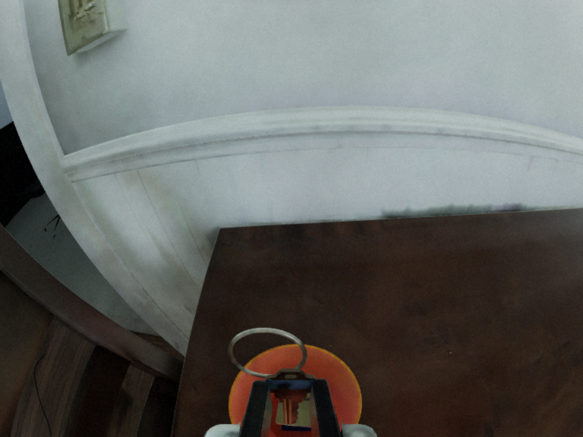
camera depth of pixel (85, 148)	29 cm
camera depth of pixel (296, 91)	26 cm
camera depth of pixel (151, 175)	32 cm
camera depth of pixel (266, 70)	24 cm
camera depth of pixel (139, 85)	24 cm
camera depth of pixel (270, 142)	28 cm
